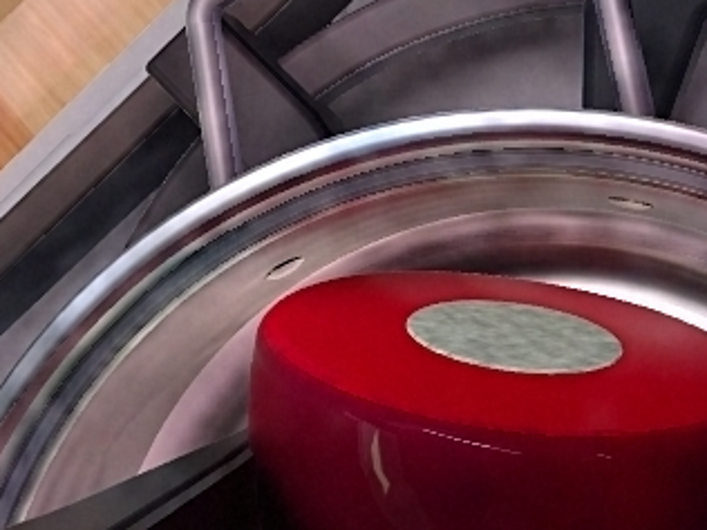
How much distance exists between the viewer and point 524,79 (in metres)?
0.135

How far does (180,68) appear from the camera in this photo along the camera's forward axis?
124 millimetres

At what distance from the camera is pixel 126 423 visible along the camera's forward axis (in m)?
0.107

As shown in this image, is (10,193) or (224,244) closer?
(224,244)

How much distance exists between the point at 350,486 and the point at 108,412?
0.106 ft

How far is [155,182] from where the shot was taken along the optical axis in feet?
0.474

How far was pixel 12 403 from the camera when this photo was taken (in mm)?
93

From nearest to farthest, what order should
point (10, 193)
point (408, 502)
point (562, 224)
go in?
1. point (408, 502)
2. point (562, 224)
3. point (10, 193)

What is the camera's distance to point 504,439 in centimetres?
7.2

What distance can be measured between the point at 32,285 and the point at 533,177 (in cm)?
7.7

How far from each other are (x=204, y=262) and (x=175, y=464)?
18 mm

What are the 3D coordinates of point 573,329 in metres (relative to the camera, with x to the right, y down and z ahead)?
(0.018, 0.005, 0.093)

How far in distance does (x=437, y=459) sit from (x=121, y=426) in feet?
0.136

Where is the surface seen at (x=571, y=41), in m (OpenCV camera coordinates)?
(0.025, -0.026, 0.134)

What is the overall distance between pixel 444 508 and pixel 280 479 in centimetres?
1.4

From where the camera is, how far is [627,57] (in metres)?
0.087

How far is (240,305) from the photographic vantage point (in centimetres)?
10.6

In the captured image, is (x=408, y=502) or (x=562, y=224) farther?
(x=562, y=224)

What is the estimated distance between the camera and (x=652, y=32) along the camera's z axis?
112 millimetres

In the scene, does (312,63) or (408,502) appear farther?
(312,63)

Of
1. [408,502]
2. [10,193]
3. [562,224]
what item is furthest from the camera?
[10,193]

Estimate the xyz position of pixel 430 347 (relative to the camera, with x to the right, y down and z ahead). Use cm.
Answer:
(0.6, 0.6, 8.6)
